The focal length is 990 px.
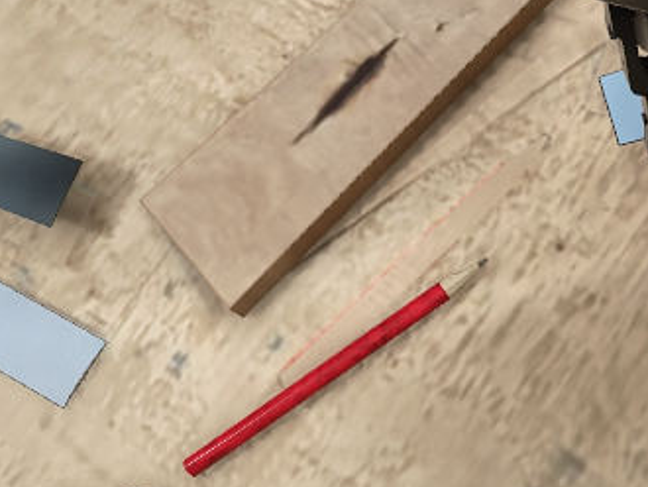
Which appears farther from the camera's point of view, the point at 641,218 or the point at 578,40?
the point at 578,40

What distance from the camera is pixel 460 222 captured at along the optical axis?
445 millimetres

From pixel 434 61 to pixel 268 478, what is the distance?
202 mm

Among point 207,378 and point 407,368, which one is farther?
point 207,378

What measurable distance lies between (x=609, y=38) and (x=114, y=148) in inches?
9.95

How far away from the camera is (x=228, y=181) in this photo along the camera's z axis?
469mm

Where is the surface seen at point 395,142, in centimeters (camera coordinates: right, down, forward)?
(3.3, -4.6, 45.1)

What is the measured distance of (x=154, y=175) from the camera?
0.504m

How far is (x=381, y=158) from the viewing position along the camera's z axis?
452 mm

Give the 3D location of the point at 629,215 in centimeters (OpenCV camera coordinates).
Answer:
(13.3, -1.2, 42.2)

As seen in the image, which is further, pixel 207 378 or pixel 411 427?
pixel 207 378

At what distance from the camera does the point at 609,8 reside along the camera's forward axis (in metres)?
0.328

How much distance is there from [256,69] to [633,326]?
227 millimetres

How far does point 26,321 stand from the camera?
497 mm

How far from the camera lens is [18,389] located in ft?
1.608

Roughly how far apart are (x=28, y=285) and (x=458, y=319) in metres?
0.219

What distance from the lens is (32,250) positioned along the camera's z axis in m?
0.512
